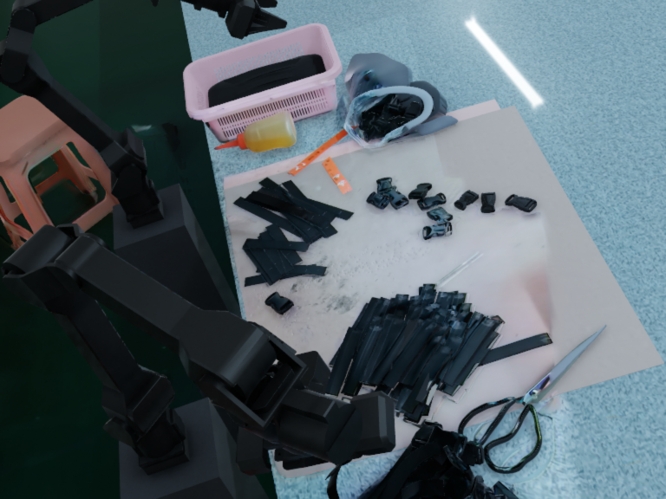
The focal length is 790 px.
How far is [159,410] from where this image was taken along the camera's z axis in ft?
3.279

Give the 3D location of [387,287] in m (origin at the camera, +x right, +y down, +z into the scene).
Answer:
(0.084, 0.059, 1.233)

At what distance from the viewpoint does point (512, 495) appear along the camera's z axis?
912 mm

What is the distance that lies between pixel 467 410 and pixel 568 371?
142 millimetres

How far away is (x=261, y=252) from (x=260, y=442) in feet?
1.738

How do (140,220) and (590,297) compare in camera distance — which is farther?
(140,220)

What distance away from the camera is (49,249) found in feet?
2.695

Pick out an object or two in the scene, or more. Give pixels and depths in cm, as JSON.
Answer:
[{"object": "pink plastic basket", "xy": [311, 89], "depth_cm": 157.6}, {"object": "black strap", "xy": [274, 275], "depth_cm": 130.9}, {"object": "orange strip", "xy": [335, 172], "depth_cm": 147.3}, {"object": "yellow glue bottle", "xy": [263, 133], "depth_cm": 154.0}]

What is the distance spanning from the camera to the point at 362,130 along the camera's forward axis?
151.8 cm

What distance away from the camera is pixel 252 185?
59.49 inches

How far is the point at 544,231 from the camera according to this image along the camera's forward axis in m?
1.236

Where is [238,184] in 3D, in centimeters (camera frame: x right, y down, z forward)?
(-18.1, -12.4, 152.4)

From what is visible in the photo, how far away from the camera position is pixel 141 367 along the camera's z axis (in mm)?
1001

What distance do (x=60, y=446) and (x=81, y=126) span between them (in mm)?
1123

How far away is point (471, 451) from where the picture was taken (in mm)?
965

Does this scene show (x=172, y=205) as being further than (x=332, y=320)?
Yes

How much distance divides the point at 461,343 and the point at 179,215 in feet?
2.125

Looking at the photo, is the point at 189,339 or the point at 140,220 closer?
the point at 189,339
